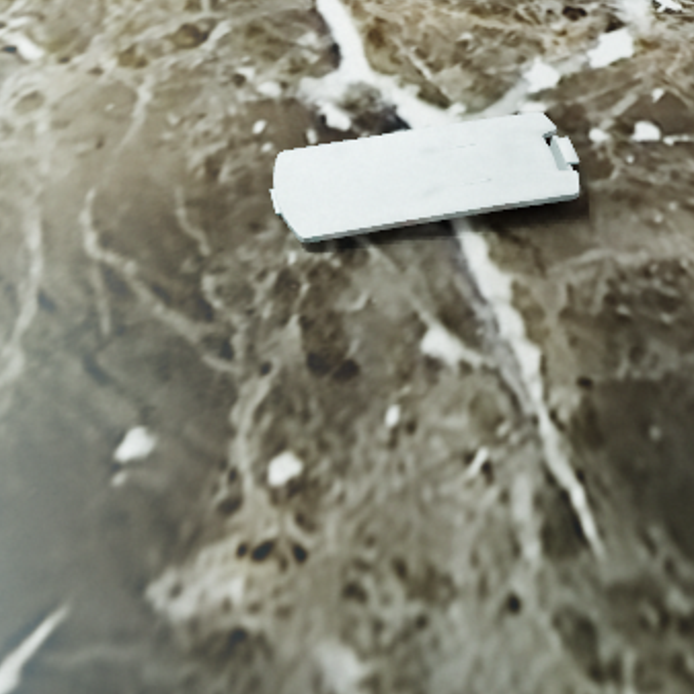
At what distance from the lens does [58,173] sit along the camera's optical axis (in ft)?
0.902

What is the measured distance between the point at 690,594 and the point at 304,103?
13.2 cm

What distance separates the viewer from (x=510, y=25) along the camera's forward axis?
31.0 cm

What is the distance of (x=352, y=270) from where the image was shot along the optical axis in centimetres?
26.2

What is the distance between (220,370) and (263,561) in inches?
1.56

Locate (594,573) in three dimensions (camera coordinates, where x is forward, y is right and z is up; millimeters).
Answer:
(223, 40, -36)

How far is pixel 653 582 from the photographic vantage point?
223 mm

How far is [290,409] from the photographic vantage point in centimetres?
24.1

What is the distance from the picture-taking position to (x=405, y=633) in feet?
0.706

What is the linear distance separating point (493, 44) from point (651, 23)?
0.127ft

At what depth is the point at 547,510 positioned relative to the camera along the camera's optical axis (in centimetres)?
23.0

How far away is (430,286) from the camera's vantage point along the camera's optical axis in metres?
0.260

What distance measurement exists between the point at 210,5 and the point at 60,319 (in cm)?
9.8

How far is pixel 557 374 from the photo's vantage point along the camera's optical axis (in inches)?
9.75

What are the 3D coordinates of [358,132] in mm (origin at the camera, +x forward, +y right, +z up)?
(286, 2, 46)

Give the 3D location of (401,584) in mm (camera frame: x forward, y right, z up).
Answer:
(221, 9, -38)

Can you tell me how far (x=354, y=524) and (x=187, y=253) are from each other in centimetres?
6.8
